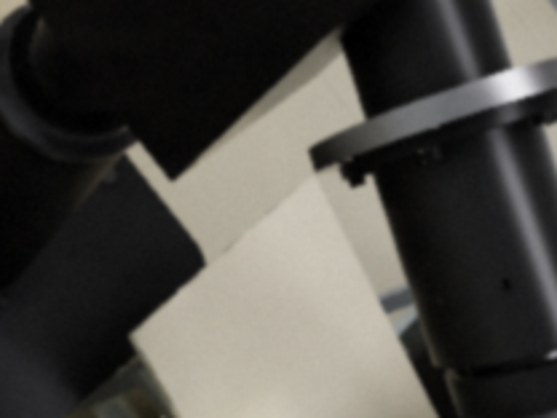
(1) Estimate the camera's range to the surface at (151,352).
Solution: 1056 millimeters
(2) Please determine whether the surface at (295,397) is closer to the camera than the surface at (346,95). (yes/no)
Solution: yes
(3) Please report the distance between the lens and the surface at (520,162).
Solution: 454 millimeters
